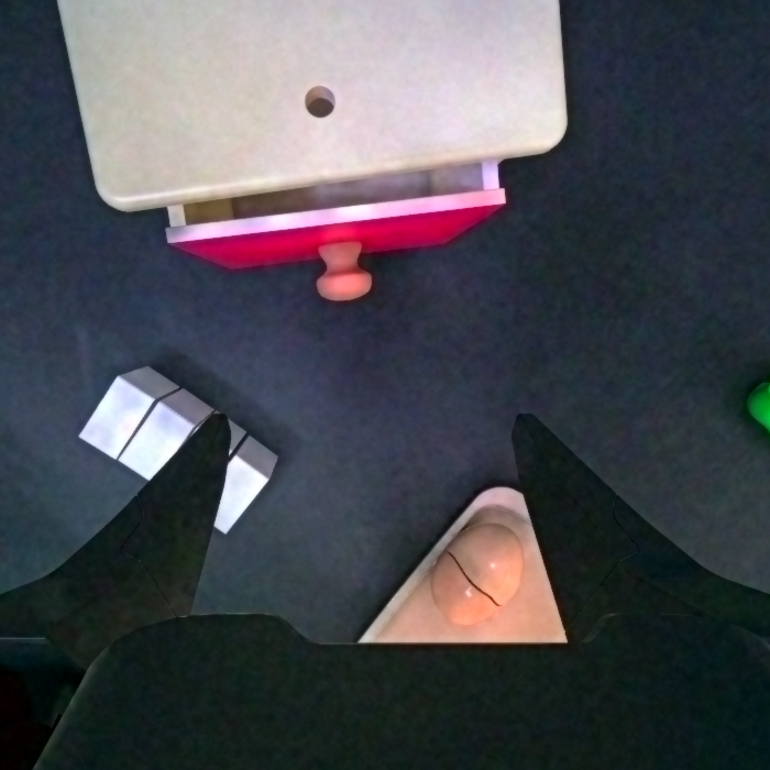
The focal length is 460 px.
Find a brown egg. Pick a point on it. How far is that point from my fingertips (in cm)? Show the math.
Where the fingertips would meet: pixel (371, 425), depth ≈ 14.1 cm
Brown egg: pixel (495, 568), depth ≈ 24.0 cm
Ahead = object depth - fingertip depth = 24.0 - 14.1 = 9.9 cm
Right of the fingertips ≈ 6.8 cm
Down from the fingertips ≈ 8.7 cm
Straight-line distance = sqrt(ahead^2 + right^2 + down^2) = sqrt(9.9^2 + 6.8^2 + 8.7^2) = 14.8 cm
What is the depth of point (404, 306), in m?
0.264
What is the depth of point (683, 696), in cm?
2.3
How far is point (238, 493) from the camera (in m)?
0.235
